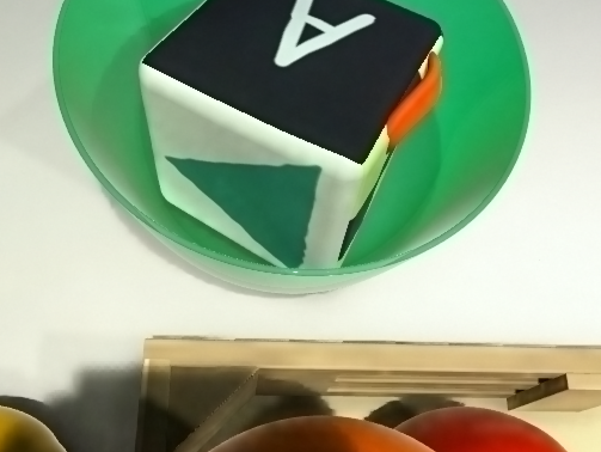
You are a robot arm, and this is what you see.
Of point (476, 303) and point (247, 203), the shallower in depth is point (247, 203).
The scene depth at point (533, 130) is 30.8 centimetres.
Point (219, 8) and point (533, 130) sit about 17.3 centimetres from each other.
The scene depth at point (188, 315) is 25.3 centimetres.
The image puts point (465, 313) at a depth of 26.5 centimetres.
